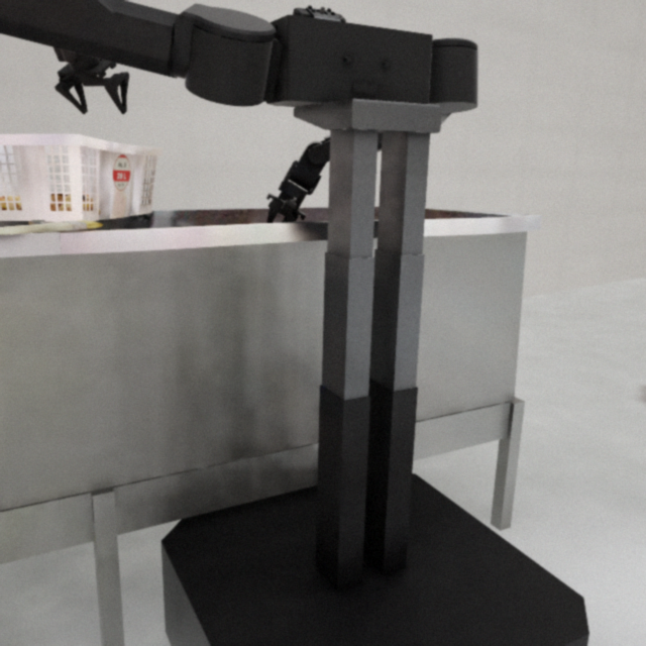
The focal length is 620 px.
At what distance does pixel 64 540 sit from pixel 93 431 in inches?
8.22

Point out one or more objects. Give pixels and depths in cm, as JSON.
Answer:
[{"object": "white plastic basket", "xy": [127, 163], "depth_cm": 141.6}]

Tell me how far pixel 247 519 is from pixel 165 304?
0.480 metres

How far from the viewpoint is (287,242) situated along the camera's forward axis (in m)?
1.214

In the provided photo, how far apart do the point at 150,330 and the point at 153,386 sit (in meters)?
0.106

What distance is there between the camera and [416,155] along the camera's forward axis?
94.3 cm

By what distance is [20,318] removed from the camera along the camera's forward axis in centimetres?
101.7

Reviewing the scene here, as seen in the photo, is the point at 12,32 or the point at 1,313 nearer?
the point at 12,32

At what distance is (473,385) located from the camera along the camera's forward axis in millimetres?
1542

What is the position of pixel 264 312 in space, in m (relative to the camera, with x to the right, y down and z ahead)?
(-0.114, -0.021, 1.225)

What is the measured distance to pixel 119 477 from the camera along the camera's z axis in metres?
1.159

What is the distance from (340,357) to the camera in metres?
0.981

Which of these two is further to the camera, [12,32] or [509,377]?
[509,377]

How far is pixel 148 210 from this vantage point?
62.54 inches

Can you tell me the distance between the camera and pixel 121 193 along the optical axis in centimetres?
141.0

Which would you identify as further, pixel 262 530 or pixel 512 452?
pixel 512 452

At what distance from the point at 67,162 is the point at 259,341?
80.4cm

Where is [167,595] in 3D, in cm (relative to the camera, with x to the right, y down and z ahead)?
(-30.1, 52.5, 120.3)
